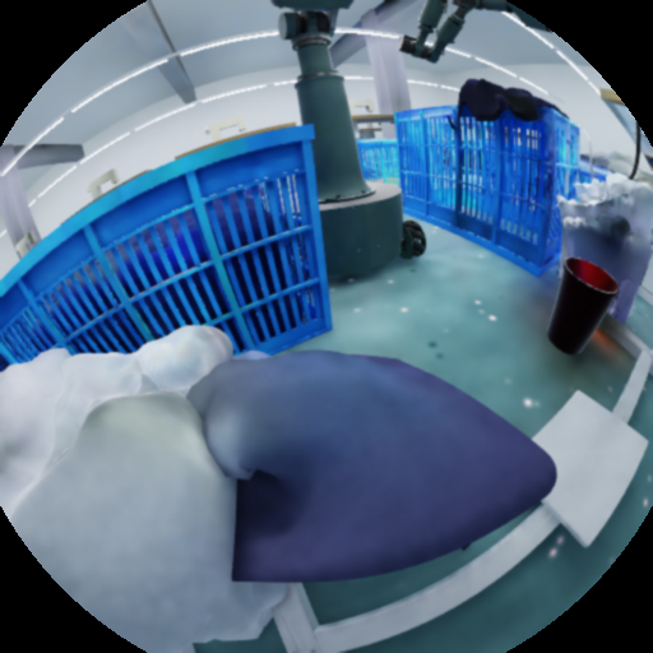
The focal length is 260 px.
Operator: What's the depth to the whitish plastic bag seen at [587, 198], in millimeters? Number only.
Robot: 454
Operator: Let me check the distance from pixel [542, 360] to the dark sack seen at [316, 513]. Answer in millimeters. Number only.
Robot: 616
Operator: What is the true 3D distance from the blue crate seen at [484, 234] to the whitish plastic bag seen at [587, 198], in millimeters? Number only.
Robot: 487
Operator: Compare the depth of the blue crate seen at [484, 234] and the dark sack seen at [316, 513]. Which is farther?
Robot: blue crate
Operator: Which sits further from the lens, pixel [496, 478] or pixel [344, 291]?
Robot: pixel [344, 291]
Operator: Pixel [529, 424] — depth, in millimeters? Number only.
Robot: 356
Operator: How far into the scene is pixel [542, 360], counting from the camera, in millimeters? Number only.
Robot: 452
